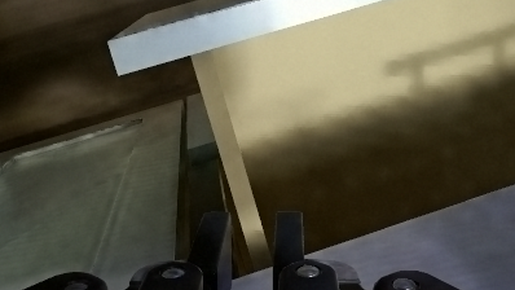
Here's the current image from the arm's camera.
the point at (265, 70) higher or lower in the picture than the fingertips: higher
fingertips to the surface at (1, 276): 0.361 m
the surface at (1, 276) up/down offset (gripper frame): down by 0.136 m
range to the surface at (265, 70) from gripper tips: 0.424 m
